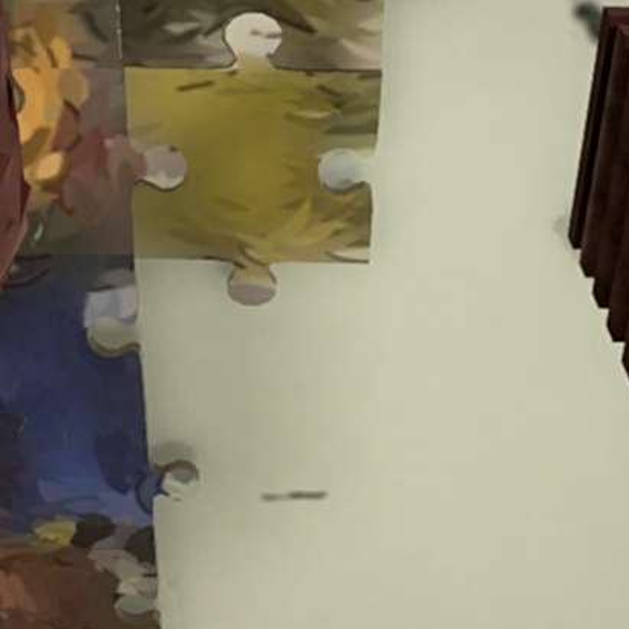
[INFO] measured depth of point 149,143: 13 centimetres.
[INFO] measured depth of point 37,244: 14 centimetres.
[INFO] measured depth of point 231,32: 12 centimetres.
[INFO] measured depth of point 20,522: 17 centimetres.
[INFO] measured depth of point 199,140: 13 centimetres.
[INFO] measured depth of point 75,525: 17 centimetres.
